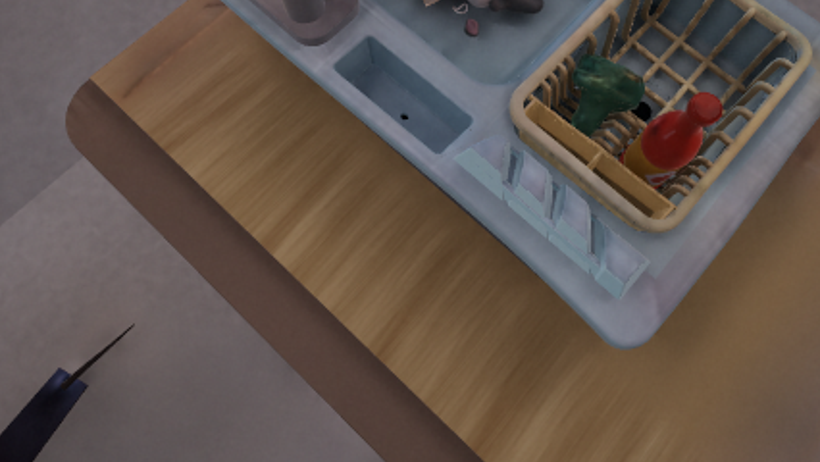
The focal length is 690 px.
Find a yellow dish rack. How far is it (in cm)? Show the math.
Position in the image: (543, 126)
Edge pixels: (583, 22), (738, 150)
Size in pixels = √((738 - 583)² + (150 - 22)²) = 201 px
Physical size ≈ 12.9 cm
Distance = focal length × physical size / size in pixels = 690 × 12.9 / 201 = 44.3 cm
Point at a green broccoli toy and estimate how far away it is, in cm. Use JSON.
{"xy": [595, 101], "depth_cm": 45.3}
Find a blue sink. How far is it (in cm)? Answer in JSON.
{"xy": [447, 76], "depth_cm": 45.3}
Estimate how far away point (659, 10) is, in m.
0.53
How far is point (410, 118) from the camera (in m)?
0.48
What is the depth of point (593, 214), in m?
0.42
